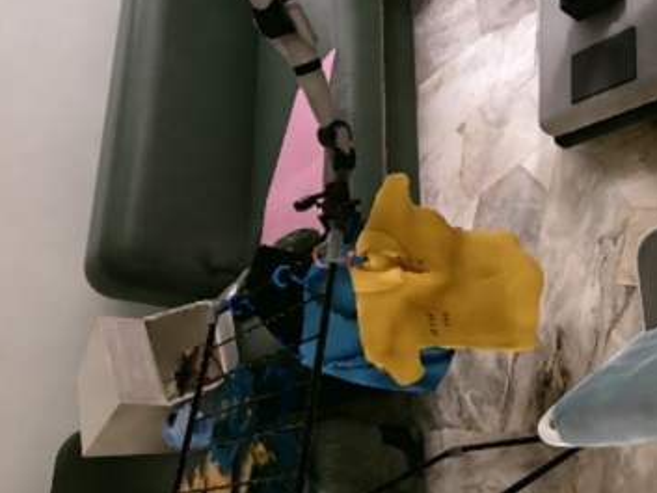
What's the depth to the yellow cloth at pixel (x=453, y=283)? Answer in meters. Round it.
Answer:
I'd estimate 1.7 metres.
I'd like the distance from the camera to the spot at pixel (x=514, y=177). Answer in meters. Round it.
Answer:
I'd say 2.2 metres.
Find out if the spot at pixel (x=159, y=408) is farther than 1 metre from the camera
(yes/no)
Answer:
Yes
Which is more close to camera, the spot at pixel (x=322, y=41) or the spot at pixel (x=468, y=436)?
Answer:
The spot at pixel (x=468, y=436) is nearer the lens.
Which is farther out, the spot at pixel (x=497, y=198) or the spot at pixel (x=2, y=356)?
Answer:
Looks like the spot at pixel (x=2, y=356).
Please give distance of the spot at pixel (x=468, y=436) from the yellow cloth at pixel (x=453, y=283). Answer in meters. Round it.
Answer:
Best guess: 0.7 metres.
